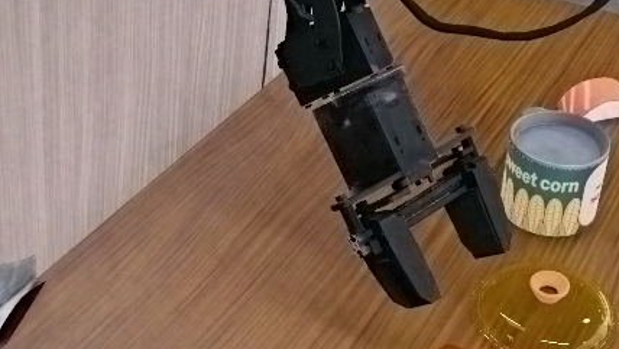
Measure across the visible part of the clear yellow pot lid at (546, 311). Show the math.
Physical span: about 8.8 cm
Edge pixels: (474, 291), (617, 331)
Apparent span = sqrt((617 - 474)^2 + (331 - 291)^2) = 148 px
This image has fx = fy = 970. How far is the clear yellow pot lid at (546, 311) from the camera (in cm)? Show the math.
Distance = focal length * physical span / apparent span = 970 * 8.8 / 148 = 57.7 cm
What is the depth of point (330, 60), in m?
0.467
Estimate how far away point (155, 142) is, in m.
0.648
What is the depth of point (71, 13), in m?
0.535
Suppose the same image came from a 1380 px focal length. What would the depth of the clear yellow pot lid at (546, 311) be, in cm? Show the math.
Distance = focal length * physical span / apparent span = 1380 * 8.8 / 148 = 82.1 cm
